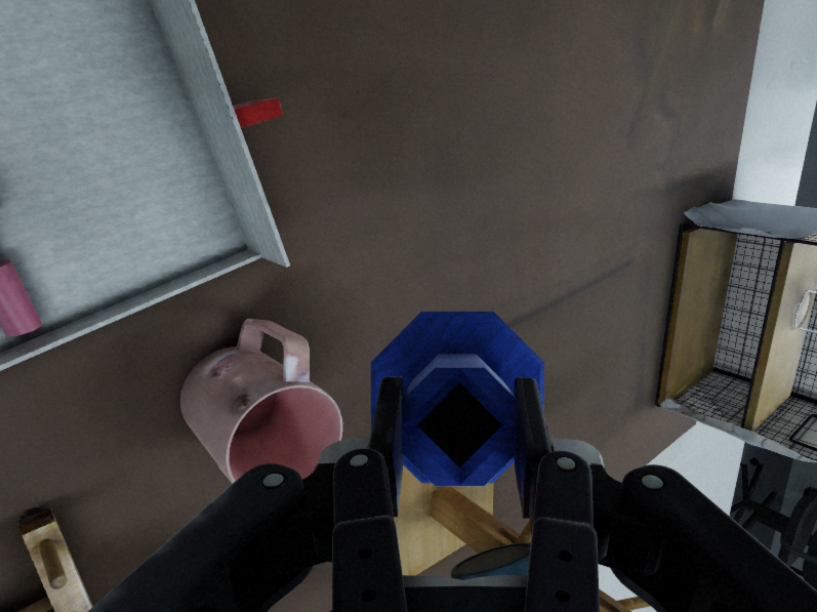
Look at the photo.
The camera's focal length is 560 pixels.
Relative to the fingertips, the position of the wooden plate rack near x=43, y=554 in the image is lower.
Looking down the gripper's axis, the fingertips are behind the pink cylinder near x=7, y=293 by 13.7cm.
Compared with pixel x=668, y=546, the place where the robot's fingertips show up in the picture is higher.
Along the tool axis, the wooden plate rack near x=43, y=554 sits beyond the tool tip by 9.9cm.
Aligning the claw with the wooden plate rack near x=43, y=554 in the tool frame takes 25.2cm left and 17.9cm down.
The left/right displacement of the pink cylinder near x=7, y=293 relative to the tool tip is 24.3cm left.
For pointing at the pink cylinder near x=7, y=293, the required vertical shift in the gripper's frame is down.
